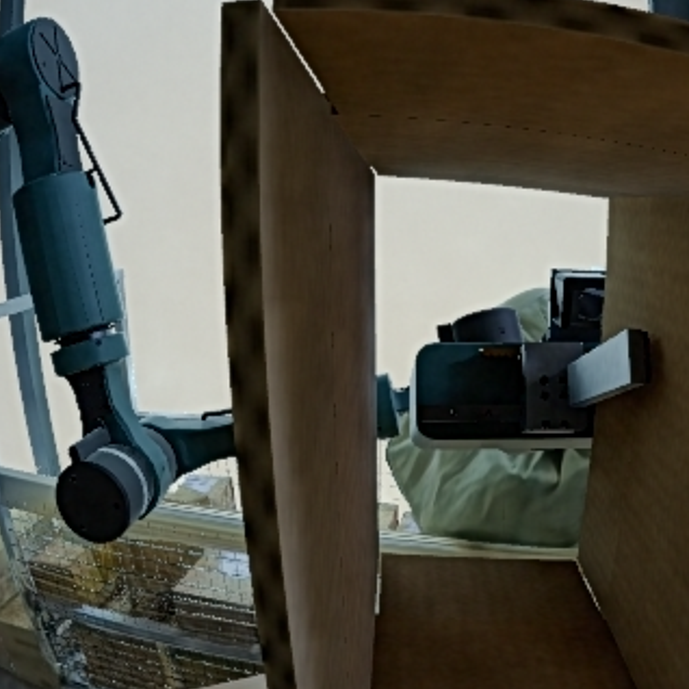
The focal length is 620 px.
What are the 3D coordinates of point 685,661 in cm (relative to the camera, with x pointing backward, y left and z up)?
(-13.6, -9.3, -8.7)

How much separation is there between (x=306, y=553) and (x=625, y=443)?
175 mm

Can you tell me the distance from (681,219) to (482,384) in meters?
0.125

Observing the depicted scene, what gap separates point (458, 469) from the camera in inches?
33.68

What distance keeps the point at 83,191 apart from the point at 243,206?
0.419 meters

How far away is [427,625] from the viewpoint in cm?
20.8

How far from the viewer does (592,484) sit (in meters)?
0.238

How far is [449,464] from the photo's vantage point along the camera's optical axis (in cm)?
87.2

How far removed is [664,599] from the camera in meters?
0.157

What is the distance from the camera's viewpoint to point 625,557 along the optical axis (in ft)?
0.635

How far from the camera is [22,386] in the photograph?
1598 mm

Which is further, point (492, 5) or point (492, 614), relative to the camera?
point (492, 614)

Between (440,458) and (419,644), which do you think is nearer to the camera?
(419,644)

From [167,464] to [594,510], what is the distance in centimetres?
32.2

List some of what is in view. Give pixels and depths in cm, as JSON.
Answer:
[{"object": "grey wire mesh rack", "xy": [1, 484], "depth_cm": 102.6}]

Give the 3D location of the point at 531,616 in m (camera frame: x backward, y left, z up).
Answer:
(-0.212, -0.071, -0.103)

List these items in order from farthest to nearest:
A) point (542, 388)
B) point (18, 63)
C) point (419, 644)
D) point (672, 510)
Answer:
point (18, 63)
point (542, 388)
point (419, 644)
point (672, 510)

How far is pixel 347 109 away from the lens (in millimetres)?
81
